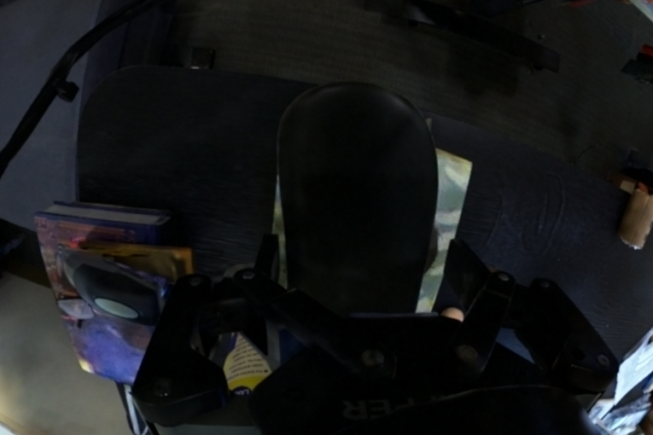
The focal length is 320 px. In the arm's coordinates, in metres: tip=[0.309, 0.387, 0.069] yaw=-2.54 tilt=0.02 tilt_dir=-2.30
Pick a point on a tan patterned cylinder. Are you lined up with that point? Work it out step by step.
Tan patterned cylinder: at (645, 204)
Spot straight below the gripper: (359, 233)
Gap right in the image ≈ 0.437 m
Gap up in the image ≈ 0.013 m
Image right, in the arm's axes = (cos(yaw), sin(yaw)) = (cos(-2.54), sin(-2.54)) = (-0.824, -0.566)
Image up, in the arm's axes = (-sin(yaw), cos(yaw)) = (0.566, -0.824)
Move = gap right × image right + gap up × image up = 0.437 × (-0.824, -0.566) + 0.013 × (0.566, -0.824) = (-0.353, -0.258) m
New position = tip + move = (0.309, 0.387) + (-0.353, -0.258) = (-0.044, 0.129) m
Length of the move = √((-0.353)² + (-0.258)²) = 0.437 m
Lined up (within 0.02 m)? 0.437 ≥ 0.02, so no
